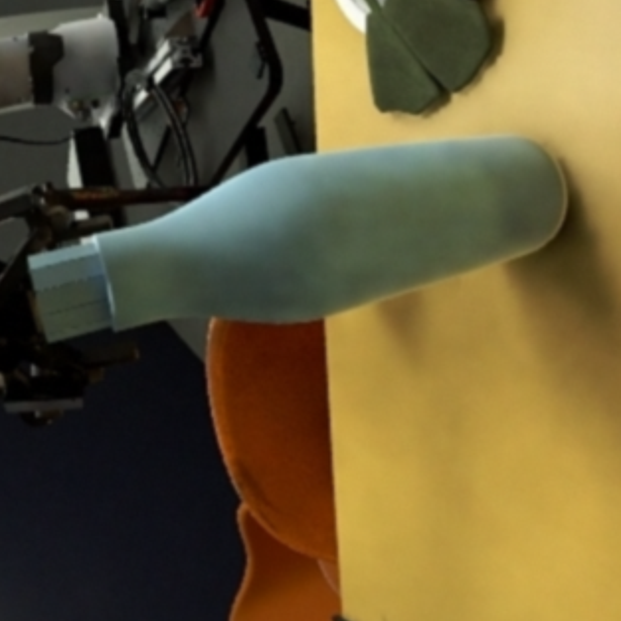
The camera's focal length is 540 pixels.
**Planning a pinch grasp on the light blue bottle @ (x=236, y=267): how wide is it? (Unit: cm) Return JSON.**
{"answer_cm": 6.5}

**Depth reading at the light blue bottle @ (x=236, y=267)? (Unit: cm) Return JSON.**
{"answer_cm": 18.8}

